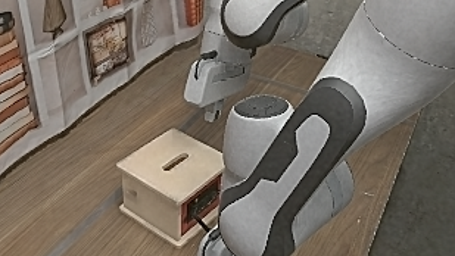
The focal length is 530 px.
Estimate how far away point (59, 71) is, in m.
1.081
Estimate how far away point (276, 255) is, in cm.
55.0
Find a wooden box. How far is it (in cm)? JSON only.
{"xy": [156, 175], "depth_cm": 90.0}
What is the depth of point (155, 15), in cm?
141.0
